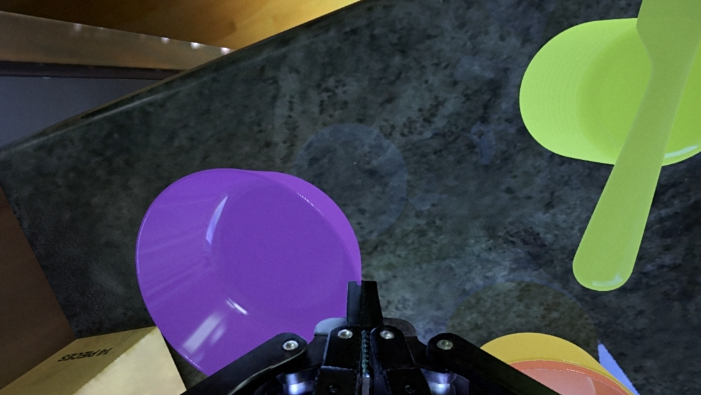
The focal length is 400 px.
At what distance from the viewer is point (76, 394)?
0.272 metres

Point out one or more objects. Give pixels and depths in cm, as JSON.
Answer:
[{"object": "yellow-green knife", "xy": [639, 159], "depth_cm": 15.5}]

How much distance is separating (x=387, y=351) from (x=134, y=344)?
0.936 feet

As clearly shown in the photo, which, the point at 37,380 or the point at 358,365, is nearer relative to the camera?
the point at 358,365

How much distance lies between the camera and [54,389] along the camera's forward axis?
11.22 inches

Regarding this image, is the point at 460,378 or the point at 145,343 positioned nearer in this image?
the point at 460,378

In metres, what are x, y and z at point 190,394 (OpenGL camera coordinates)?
(-0.044, -0.055, -0.108)

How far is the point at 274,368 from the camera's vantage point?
0.394ft

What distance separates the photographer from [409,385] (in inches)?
4.17

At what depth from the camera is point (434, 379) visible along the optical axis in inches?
4.97

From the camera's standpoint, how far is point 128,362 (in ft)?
1.033

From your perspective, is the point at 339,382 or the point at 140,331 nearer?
the point at 339,382

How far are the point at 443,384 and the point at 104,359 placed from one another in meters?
0.298

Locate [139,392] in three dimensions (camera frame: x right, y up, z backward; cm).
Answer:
(-17.1, -15.9, -31.7)

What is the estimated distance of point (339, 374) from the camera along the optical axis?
11.0cm

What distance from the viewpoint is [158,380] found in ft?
1.106

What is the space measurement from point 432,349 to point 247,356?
5.9 cm

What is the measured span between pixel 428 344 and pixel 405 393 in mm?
29
